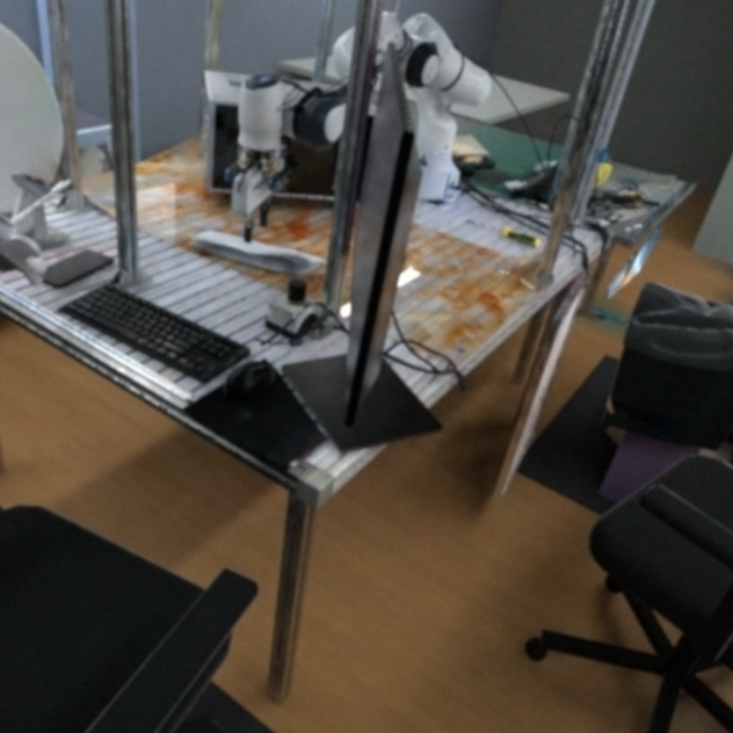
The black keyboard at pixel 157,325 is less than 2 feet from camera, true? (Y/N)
N.
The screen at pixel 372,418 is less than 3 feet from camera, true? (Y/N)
N.
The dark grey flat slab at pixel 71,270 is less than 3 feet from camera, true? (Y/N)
N.
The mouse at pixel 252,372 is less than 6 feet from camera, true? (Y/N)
Y.
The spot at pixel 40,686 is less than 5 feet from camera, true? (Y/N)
Y.
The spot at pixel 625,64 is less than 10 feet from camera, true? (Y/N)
Y.
